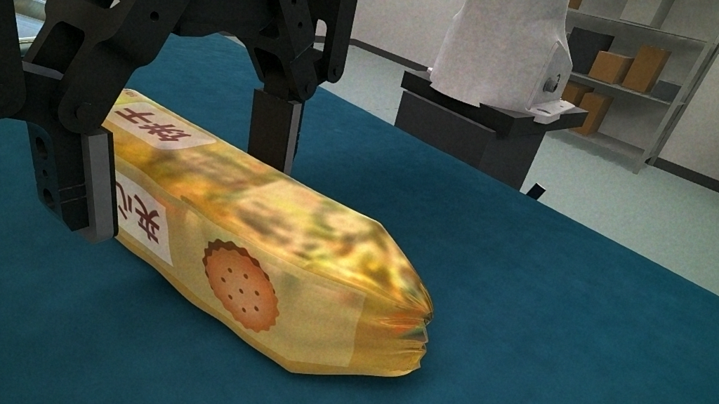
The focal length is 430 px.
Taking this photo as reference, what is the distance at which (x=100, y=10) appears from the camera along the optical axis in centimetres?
10.8

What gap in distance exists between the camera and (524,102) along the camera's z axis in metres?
0.490

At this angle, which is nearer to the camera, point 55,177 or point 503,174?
point 55,177

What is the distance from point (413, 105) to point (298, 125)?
380mm

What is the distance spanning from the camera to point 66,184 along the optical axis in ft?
0.394

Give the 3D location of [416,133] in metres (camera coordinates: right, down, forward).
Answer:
(0.074, -0.089, 0.555)

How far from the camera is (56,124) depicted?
11.1 centimetres

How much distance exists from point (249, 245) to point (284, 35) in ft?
0.254

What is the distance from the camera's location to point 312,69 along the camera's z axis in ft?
0.585

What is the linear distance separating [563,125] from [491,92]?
0.138 m

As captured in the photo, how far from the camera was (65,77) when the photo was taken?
0.107 m

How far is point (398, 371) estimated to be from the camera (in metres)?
0.143

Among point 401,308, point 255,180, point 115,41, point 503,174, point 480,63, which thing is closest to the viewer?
point 115,41

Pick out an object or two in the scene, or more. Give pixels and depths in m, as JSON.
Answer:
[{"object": "yellow biscuit packet", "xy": [255, 254], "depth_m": 0.126}]

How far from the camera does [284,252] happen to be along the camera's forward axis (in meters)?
0.125

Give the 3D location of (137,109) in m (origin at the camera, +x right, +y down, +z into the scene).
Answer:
(-0.098, -0.041, 0.189)

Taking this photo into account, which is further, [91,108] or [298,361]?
[298,361]

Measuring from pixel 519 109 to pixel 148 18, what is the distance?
0.456 meters
